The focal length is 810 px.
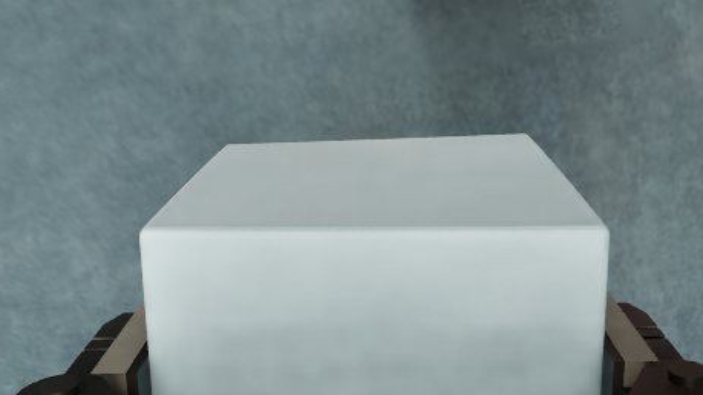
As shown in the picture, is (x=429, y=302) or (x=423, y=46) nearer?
(x=429, y=302)

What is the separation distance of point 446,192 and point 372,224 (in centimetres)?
2.1

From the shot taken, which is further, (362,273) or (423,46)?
(423,46)

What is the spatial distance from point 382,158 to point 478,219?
0.148 ft

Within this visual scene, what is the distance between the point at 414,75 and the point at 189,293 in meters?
0.36

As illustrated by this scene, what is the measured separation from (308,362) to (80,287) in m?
0.40

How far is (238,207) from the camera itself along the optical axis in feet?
0.42

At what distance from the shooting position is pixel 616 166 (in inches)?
18.59

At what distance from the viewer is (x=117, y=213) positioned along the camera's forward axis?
1.569 feet

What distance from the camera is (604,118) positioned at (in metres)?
0.47

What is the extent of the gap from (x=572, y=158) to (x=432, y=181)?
350 mm

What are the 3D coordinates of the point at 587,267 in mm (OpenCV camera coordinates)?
(34, 10, 116)

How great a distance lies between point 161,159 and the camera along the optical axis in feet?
1.54

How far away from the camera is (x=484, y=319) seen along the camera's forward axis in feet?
0.39

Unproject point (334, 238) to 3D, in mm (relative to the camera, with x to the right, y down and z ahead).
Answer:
(-2, 6, 116)

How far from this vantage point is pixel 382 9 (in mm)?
451

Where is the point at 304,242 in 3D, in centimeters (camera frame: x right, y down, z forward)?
(-0.7, 0.6, 11.6)

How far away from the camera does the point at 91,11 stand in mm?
452

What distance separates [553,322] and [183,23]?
1.230 ft

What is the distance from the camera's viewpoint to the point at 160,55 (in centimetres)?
45.7

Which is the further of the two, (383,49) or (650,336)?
(383,49)
